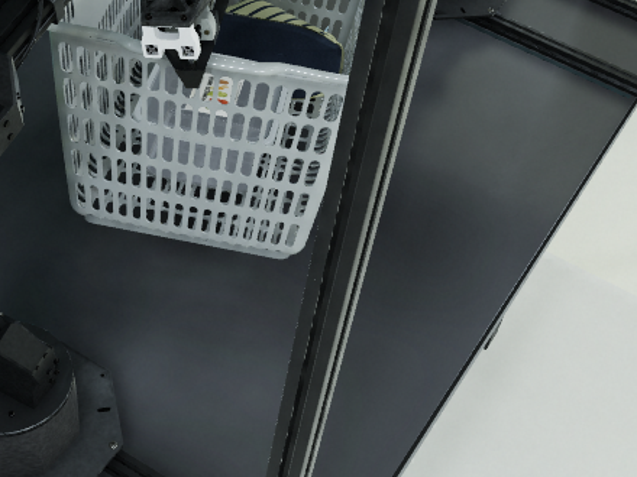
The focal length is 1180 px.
What is the Euclidean distance between the spot at pixel (233,23) and the spot at pixel (148,52) (cm)? No need to be exact. 48 centimeters
Depth check: which is nearer the camera, the spot at pixel (453,195) or the spot at pixel (148,52)? the spot at pixel (148,52)
Now find how far the spot at pixel (323,334) is from the spot at pixel (453,195). In cm, please. No need to be exact. 91 centimeters
Verify: the spot at pixel (285,369) has smaller depth from the camera than the spot at pixel (233,23). Answer yes or no. yes
Compute the depth of the spot at pixel (323,334) in camera coordinates. In cm, please. No need to be exact. 55 centimeters
